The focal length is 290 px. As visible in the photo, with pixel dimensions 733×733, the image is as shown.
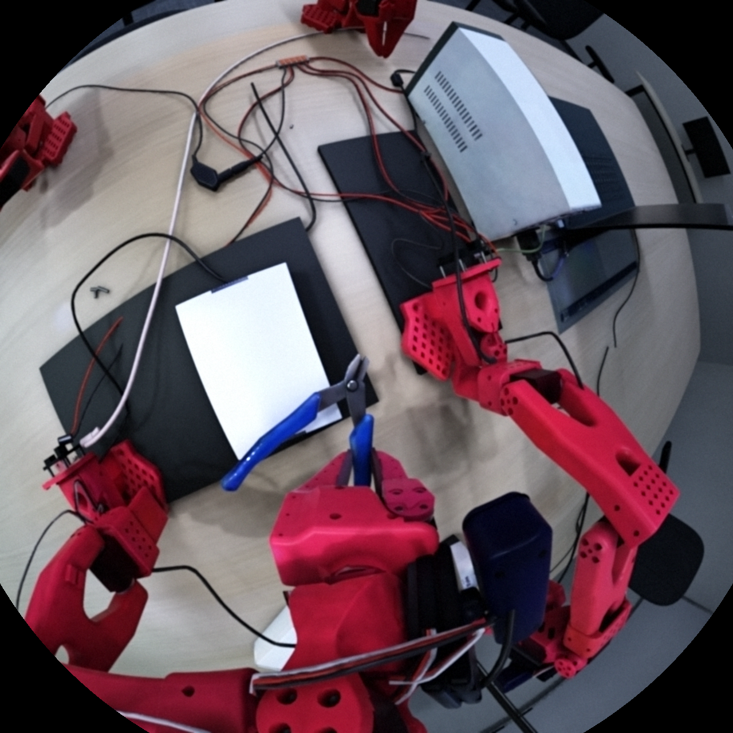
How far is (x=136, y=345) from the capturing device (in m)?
0.205

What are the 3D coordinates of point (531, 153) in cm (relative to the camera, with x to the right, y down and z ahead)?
(14.0, -18.1, 17.5)

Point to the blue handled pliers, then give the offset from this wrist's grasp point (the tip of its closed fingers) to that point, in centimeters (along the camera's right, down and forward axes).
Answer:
(278, 434), offset (-5.6, -1.9, -2.6)

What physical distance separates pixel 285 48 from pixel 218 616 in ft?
2.450

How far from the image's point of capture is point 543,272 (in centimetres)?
33.9

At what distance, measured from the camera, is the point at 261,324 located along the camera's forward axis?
0.682 ft

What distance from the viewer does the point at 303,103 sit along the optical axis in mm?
227

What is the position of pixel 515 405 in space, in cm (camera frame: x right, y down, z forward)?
(9.9, 2.6, 17.7)

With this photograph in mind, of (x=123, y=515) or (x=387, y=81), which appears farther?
(x=387, y=81)

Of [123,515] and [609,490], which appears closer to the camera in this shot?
[609,490]

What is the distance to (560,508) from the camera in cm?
42.0

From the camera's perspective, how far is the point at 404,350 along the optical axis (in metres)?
0.282

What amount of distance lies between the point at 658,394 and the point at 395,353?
0.874 m

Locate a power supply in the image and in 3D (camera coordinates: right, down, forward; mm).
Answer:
[477,83], at (103, -262, 166)

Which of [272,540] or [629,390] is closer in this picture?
[272,540]

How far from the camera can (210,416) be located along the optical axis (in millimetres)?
233

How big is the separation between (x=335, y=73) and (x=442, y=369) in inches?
15.06

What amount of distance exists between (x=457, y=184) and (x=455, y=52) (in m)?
0.156

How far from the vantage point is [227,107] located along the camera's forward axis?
203 mm
